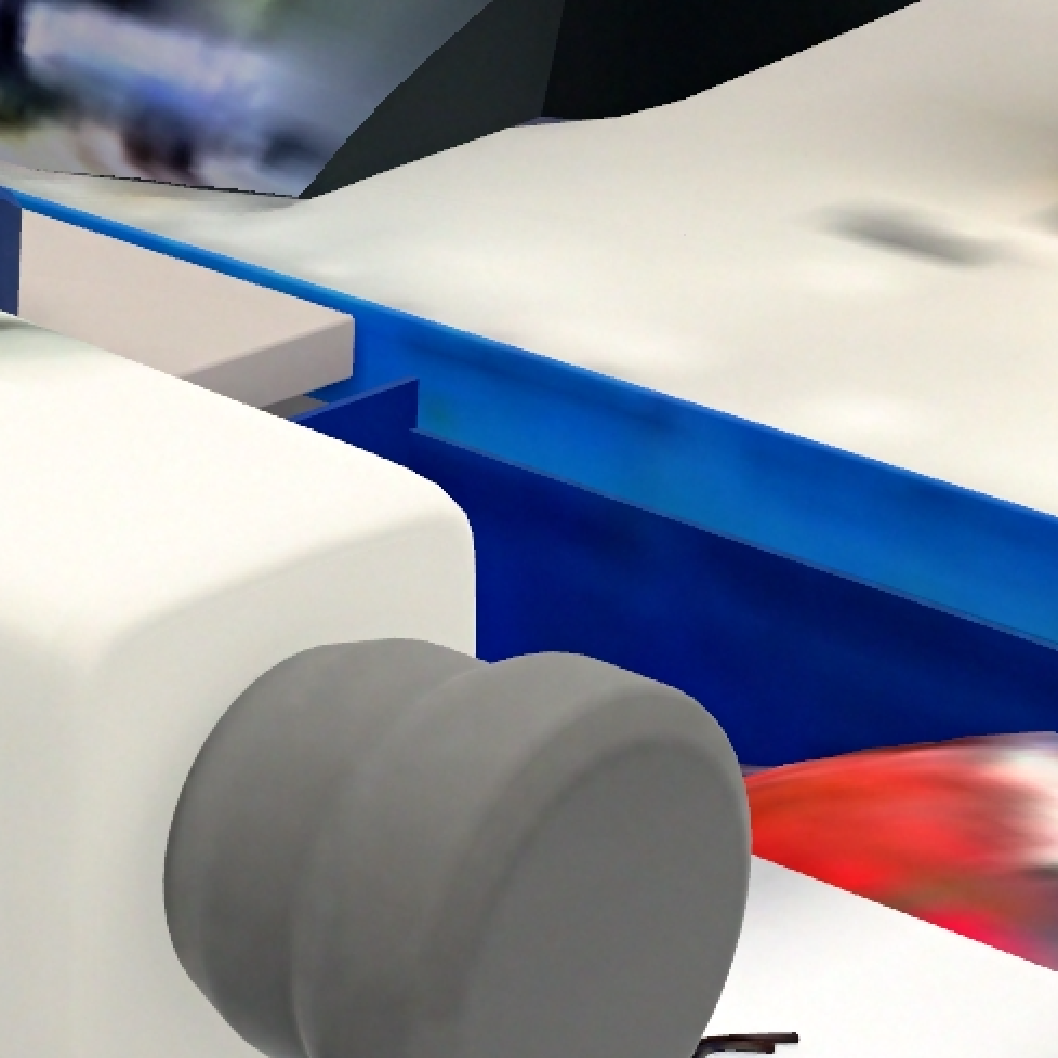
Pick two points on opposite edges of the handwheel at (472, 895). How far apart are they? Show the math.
Real size ≈ 10.0 cm
Endpoints: (190, 770), (715, 1004)
Size in the image = √((715 − 190)² + (1004 − 770)²) = 575 px
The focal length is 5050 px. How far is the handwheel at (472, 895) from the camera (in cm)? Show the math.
Depth = focal length × real size / size in the image = 5050 × 10.0 / 575 = 87.8 cm
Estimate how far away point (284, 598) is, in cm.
87.5
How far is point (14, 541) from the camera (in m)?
0.863
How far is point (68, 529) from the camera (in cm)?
86.9
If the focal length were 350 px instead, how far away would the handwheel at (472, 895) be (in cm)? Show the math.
Depth = focal length × real size / size in the image = 350 × 10.0 / 575 = 6.1 cm
